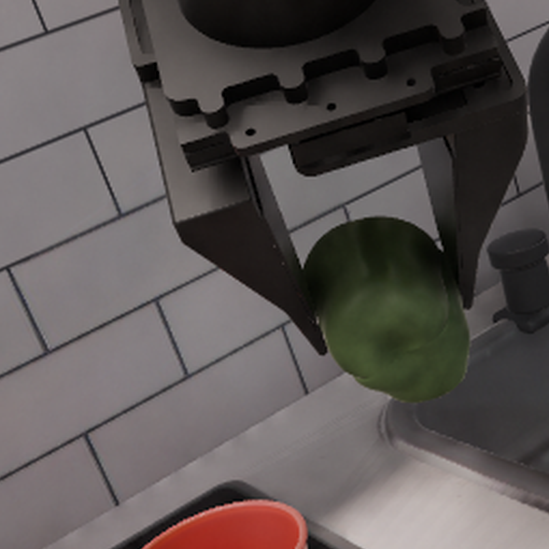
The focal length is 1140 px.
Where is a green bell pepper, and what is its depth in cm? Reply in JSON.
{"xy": [407, 285], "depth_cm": 31.7}
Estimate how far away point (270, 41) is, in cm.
27.4
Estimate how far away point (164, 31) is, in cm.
28.4
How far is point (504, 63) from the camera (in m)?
0.29
